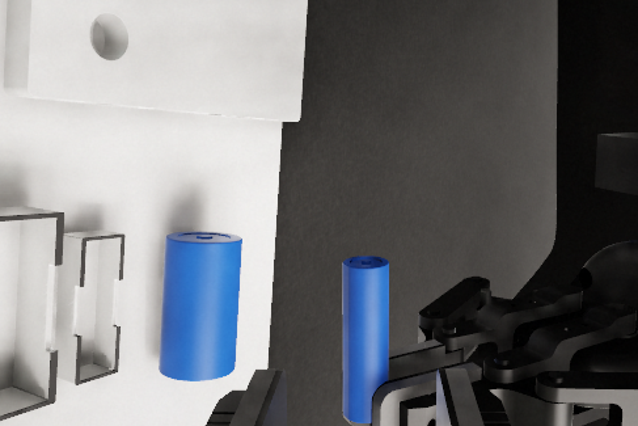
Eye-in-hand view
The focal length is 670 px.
Input: Left or right of the claw is the large blue cylinder near (194, 351)?
A: right
B: left
Output: B
Input: Is the spot at pixel (494, 337) positioned to the left or right of the gripper in this frame?
A: right
B: left
Output: A
Input: Where do I need to move, side to side and up and down, to be pointing at the thin blue rod near (375, 303)?
Output: Right: 0.3 centimeters and up: 1.2 centimeters.
Input: The spot at pixel (307, 222): nearer than 50 centimeters to the end effector's fingertips?
A: Yes
B: No
Output: A
Input: How far forward must the end effector still travel before its fingertips draw even with the thin blue rod near (375, 303)?
A: 1.6 centimeters
B: 2.7 centimeters
C: 4.5 centimeters
Output: C
Input: Give the along-axis distance from the fingertip plane to the large blue cylinder near (194, 351).
A: 6.9 centimeters
B: 4.1 centimeters
C: 11.7 centimeters
Output: C
